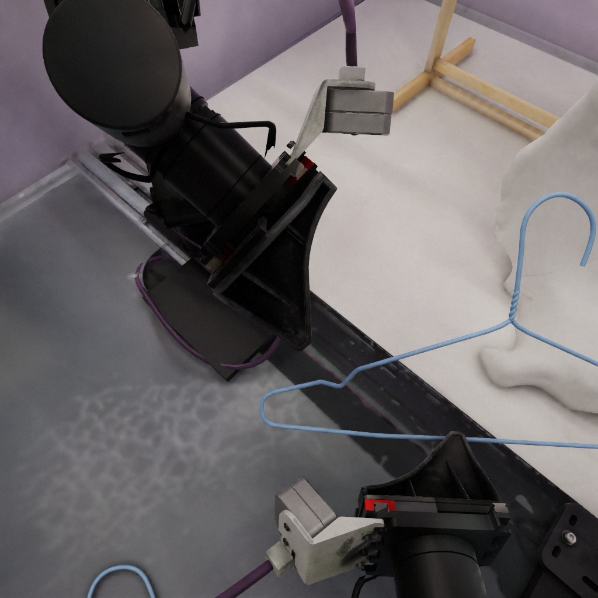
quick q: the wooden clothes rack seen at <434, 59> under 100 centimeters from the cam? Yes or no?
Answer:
Yes
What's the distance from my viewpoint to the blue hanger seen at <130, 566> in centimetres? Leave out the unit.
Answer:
40.5
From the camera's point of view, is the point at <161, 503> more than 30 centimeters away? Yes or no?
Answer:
Yes
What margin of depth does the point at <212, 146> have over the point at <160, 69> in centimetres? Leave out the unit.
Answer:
7.5
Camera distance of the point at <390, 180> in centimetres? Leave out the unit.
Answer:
66.4
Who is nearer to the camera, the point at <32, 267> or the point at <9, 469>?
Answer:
point at <9, 469>
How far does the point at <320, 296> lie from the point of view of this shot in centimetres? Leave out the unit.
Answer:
56.3
